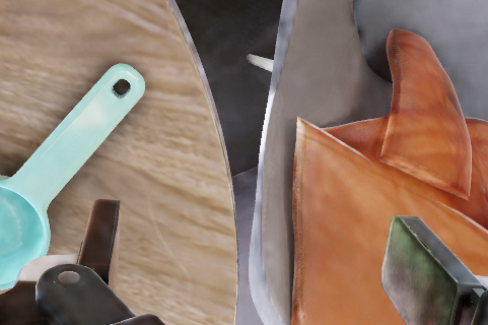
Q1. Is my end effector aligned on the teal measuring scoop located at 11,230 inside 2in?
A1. nope

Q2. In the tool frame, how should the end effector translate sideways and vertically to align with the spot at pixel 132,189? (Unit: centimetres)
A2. The gripper should go 4.1cm to the left and 6.0cm down.

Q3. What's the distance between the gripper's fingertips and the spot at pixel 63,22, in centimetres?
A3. 17.7cm in a straight line.

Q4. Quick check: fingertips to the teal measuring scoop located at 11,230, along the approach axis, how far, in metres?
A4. 0.164m along the approach axis.

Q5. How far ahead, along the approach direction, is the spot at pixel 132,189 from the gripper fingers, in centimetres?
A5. Approximately 16.3cm.

